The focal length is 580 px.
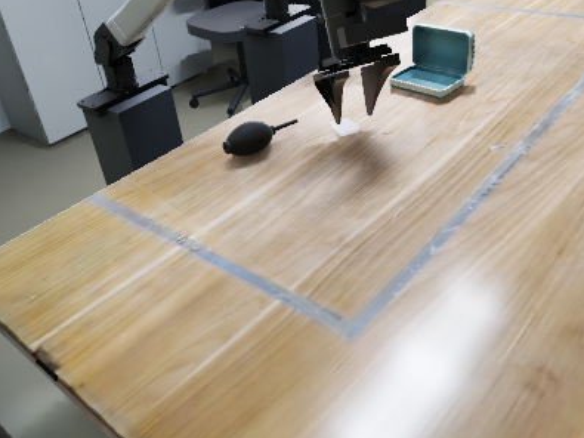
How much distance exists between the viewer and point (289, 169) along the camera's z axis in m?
0.878

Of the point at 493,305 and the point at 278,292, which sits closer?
the point at 493,305

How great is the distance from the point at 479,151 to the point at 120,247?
53.1 centimetres

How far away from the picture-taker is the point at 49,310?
26.33 inches

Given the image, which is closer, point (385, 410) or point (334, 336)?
point (385, 410)

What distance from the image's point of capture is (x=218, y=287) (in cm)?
67.4

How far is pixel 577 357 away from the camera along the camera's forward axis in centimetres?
55.0

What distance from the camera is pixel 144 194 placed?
0.860 m

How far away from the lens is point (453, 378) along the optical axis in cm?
54.3

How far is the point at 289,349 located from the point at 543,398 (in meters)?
0.232

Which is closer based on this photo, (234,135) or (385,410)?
(385,410)

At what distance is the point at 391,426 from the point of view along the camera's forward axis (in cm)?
50.7

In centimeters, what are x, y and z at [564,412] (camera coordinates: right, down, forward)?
(22.8, 16.2, 50.6)

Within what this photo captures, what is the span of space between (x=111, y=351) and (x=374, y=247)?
0.325 metres

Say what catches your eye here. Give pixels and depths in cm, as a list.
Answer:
- teal case (448,62): 106.5 cm
- black air blower (253,142): 89.1 cm

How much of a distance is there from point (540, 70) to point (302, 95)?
433mm

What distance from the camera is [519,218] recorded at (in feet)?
2.384

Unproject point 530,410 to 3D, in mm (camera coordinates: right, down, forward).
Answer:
(202, 163, 509)
